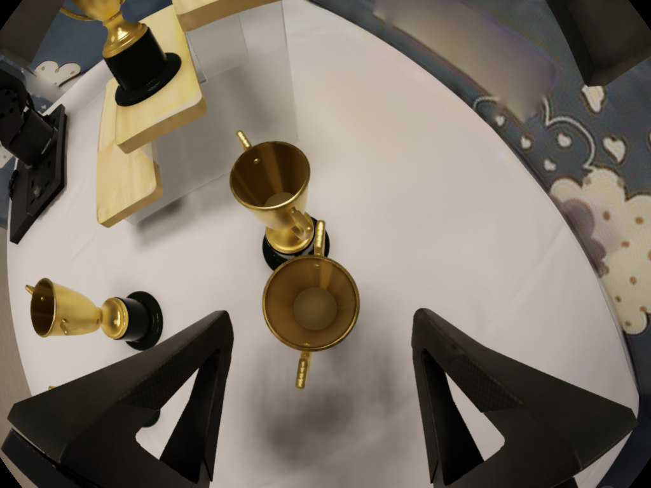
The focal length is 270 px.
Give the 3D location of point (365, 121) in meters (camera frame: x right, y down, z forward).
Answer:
(0.036, -0.111, 0.223)

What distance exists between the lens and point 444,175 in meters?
0.206

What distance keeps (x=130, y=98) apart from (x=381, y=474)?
289 mm

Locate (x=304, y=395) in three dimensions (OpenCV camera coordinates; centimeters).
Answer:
(-1.4, 10.1, 15.8)

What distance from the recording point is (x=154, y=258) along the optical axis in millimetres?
186

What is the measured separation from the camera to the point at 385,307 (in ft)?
0.576

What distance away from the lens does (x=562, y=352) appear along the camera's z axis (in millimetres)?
158

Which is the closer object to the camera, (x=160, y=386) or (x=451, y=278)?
(x=160, y=386)

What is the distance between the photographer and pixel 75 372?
153 millimetres

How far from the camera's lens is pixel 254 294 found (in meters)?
0.179

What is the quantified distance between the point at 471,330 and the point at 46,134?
1.687 feet

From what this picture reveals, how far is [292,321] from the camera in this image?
4.35 inches

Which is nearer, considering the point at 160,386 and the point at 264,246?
the point at 160,386

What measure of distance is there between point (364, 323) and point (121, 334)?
0.547 ft

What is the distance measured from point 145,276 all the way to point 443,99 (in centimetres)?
32.7

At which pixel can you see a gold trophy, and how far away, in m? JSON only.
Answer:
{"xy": [308, 318], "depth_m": 0.121}

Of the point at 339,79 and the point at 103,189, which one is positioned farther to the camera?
the point at 339,79

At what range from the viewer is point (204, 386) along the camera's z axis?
75 mm
